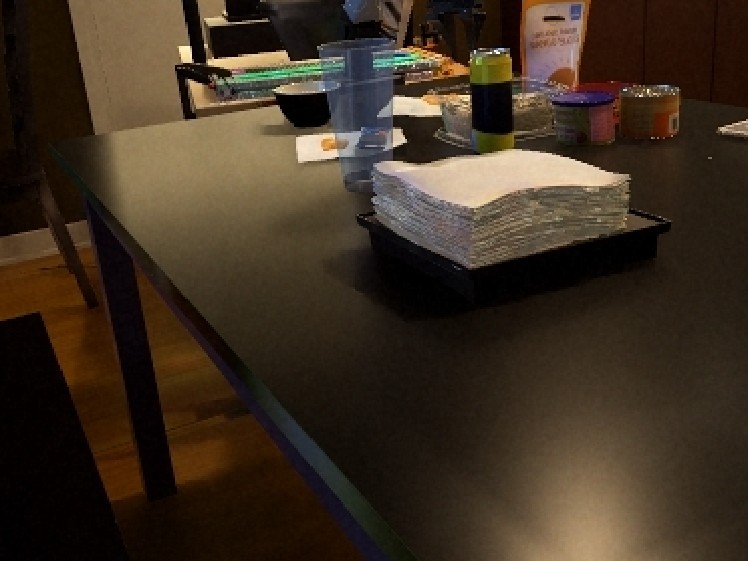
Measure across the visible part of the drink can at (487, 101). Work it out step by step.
True size ≈ 5.6 cm
Endpoints: (469, 101), (512, 101)
Apparent size = 512 - 469 = 43 px
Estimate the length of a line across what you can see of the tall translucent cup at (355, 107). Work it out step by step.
True size ≈ 19.1 cm
Endpoints: (355, 40), (355, 191)
Apparent size = 191 - 40 = 151 px
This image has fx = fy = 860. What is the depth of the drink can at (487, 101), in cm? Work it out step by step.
Depth = focal length × true size / apparent size = 860 × 5.6 / 43 = 112.0 cm
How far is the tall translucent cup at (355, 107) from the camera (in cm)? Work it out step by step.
Depth = focal length × true size / apparent size = 860 × 19.1 / 151 = 108.8 cm
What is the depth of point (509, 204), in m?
0.72
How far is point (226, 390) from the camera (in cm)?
217.4
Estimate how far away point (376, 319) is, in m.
0.72
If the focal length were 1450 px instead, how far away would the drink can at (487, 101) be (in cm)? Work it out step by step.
Depth = focal length × true size / apparent size = 1450 × 5.6 / 43 = 188.8 cm
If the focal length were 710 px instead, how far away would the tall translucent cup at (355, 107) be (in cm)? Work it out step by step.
Depth = focal length × true size / apparent size = 710 × 19.1 / 151 = 89.8 cm
